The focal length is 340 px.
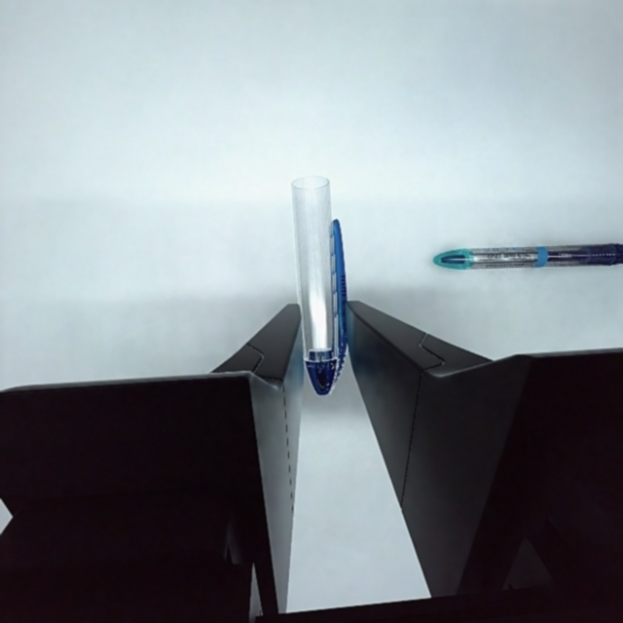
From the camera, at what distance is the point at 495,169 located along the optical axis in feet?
0.54

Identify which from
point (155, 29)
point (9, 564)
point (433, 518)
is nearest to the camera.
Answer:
point (9, 564)

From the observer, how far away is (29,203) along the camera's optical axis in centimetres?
15.6

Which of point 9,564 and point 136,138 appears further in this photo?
point 136,138

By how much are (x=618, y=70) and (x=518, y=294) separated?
0.378ft

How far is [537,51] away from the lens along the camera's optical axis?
0.530ft

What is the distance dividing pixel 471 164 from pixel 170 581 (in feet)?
0.61

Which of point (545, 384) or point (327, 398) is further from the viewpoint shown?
point (327, 398)

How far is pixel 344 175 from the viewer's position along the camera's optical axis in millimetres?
162

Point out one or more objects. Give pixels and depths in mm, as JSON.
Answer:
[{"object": "pen cap", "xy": [321, 302], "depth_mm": 99}]

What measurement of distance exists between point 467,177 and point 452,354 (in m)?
0.13

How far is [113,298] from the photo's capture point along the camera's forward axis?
16.1 cm

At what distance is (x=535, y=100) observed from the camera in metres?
0.16

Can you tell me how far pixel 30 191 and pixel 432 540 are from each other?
19.9 cm

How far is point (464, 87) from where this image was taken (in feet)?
0.53

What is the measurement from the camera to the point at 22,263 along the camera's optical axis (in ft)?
0.52

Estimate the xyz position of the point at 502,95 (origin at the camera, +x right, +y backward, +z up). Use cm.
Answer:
(9.0, -16.2, 10.2)

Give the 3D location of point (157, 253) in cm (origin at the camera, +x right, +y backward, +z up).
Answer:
(-7.2, -16.0, 2.7)
